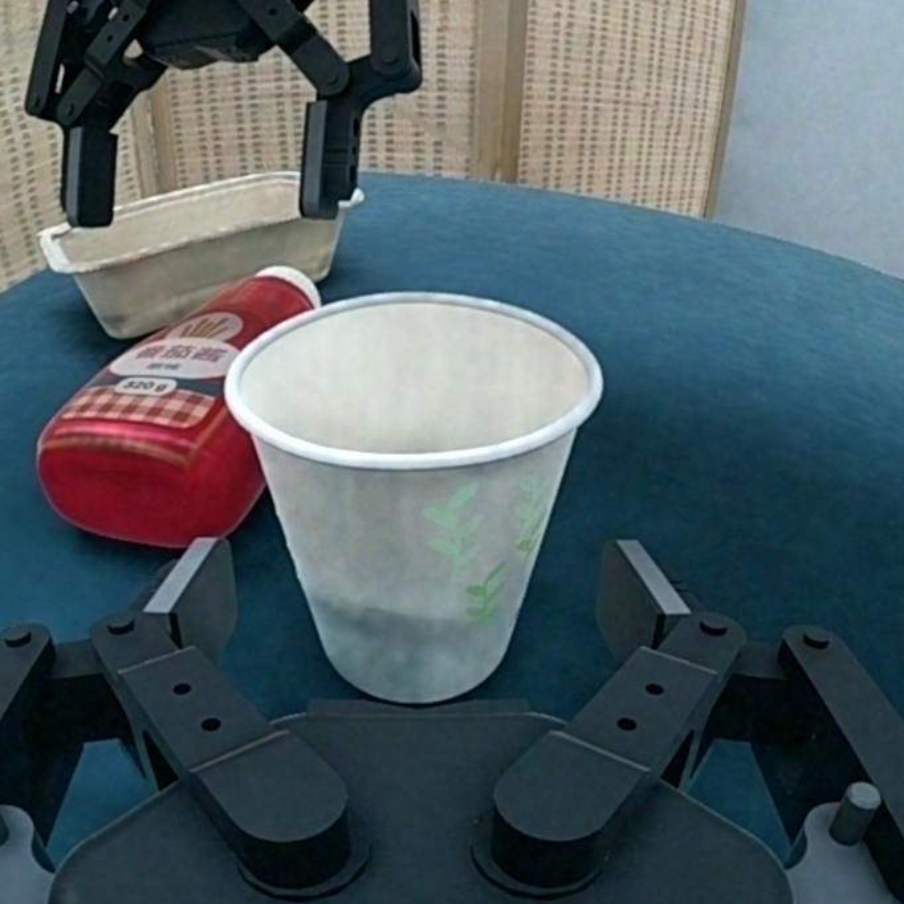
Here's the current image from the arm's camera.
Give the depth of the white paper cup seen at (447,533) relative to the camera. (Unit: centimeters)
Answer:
Approximately 11.9 centimeters.
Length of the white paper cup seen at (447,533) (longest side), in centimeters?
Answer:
Approximately 8.9 centimeters.
